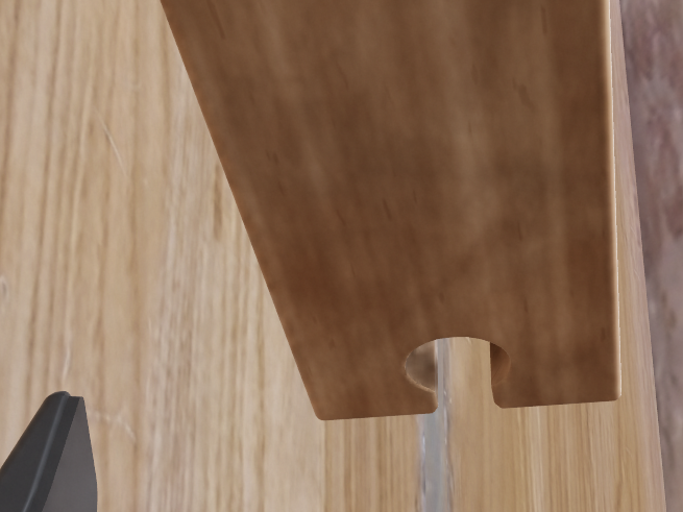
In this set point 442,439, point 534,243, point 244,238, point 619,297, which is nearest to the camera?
point 534,243

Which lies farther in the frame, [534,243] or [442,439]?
[442,439]

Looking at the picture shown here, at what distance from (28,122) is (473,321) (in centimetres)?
20.5

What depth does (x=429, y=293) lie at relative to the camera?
6.51 inches

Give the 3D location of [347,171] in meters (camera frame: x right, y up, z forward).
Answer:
(0.001, 0.008, 0.148)

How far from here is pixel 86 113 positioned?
0.373 m

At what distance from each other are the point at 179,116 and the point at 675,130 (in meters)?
0.481

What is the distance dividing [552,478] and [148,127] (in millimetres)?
280

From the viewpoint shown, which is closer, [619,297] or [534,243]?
[534,243]

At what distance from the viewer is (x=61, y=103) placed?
364 millimetres

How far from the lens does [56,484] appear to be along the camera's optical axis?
120 mm

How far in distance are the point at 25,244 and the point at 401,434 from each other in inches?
7.32

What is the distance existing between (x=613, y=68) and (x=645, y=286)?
128mm

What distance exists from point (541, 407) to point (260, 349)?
0.222m

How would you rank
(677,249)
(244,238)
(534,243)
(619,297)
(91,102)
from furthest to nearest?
(677,249) > (619,297) > (244,238) > (91,102) > (534,243)

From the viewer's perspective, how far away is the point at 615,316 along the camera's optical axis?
169mm

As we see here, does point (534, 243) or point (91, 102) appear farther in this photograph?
point (91, 102)

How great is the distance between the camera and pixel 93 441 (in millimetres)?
346

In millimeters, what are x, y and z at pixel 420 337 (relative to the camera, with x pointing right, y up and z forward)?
(9, -9, 173)

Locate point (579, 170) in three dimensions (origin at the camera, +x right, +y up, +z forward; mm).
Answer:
(24, 8, 147)

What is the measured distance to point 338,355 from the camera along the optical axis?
0.579 ft

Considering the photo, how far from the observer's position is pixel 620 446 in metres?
0.698

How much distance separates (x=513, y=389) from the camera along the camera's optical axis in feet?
0.598
